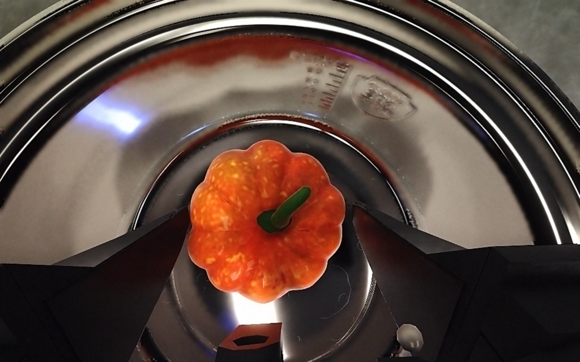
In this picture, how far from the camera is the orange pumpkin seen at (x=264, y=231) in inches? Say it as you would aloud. Four inches
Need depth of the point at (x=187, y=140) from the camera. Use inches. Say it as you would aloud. Six inches
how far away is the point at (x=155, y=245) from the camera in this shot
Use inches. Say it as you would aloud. Four inches
